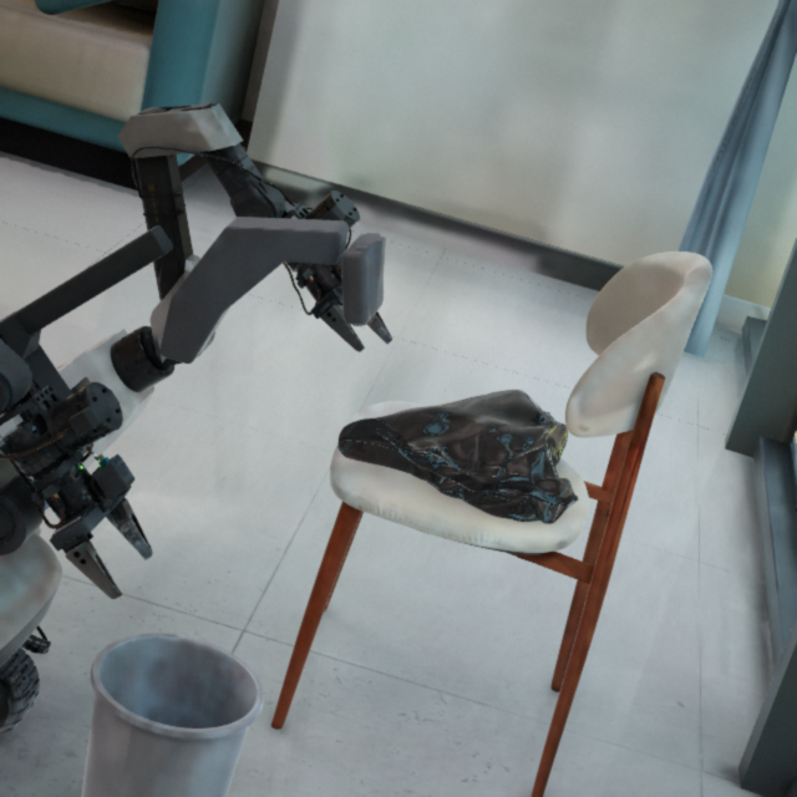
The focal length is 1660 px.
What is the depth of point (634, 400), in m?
2.314
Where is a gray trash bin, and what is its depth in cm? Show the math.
Location: (178, 701)
Edges: (92, 712), (249, 724)
Apparent span = √((249 - 92)² + (724 - 712)²) = 157 px
Physical span ≈ 20.8 cm
Distance from the camera = focal length × physical span / apparent span = 1660 × 20.8 / 157 = 219.9 cm
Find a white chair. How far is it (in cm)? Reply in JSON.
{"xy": [649, 340], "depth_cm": 225.9}
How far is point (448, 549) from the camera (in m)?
3.250
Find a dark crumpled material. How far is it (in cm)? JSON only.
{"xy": [481, 465], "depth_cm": 247.4}
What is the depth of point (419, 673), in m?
2.805
